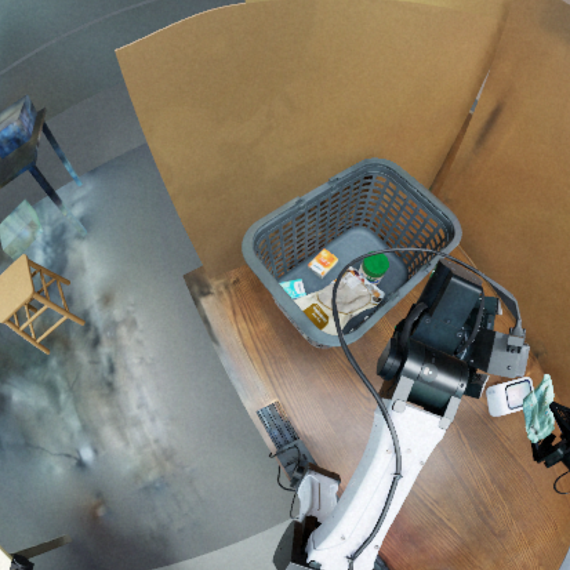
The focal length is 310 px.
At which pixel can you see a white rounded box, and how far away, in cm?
(497,399), 65.4 cm

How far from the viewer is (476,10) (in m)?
0.339

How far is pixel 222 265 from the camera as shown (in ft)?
2.748

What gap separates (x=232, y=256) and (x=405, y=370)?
0.639 meters

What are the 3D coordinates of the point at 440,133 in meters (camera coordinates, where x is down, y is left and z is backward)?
(-0.413, -0.420, -0.690)

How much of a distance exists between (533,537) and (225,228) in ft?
4.245

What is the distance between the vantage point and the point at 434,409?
253 millimetres

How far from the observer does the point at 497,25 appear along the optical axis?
1.230 ft

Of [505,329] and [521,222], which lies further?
[505,329]

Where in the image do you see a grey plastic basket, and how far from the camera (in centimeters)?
(359, 238), 88.7 centimeters

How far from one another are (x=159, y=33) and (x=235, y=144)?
252mm

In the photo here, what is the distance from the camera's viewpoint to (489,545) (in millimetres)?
509

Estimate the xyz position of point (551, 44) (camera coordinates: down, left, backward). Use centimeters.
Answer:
(-46.5, -50.7, -29.6)

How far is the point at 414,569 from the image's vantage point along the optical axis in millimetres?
513

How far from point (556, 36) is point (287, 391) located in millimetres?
1006

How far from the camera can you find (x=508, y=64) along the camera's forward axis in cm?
41.4

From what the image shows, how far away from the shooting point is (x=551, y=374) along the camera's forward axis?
0.682 metres

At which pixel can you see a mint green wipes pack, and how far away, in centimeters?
[536,399], 41.5 centimeters

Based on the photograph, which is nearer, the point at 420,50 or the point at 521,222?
the point at 420,50

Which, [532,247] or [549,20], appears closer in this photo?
[549,20]
